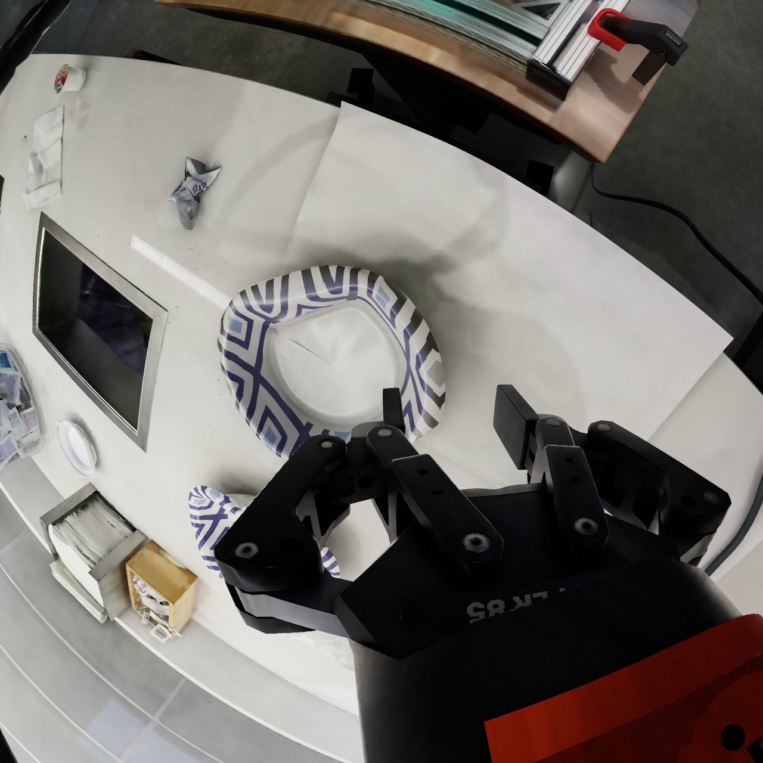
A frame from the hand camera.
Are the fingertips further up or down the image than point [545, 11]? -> down
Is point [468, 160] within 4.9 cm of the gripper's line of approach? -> no
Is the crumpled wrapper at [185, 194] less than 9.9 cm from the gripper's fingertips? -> no
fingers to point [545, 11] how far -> 32.9 cm
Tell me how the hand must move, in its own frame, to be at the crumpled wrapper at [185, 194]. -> left by 17.5 cm, up by 11.7 cm and forward by 12.9 cm
